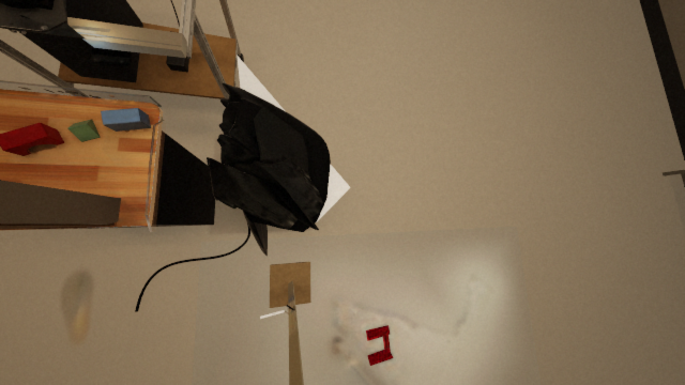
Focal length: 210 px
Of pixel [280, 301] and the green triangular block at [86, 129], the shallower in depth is the green triangular block at [86, 129].
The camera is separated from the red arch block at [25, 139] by 35.4 cm.
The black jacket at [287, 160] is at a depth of 47.9 cm.
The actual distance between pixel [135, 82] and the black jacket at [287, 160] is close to 76.6 cm.
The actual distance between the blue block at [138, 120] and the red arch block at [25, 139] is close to 16.2 cm.
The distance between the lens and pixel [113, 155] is 40.8 cm.
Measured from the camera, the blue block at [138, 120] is 40.2 cm away.
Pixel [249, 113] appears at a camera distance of 47.4 cm.
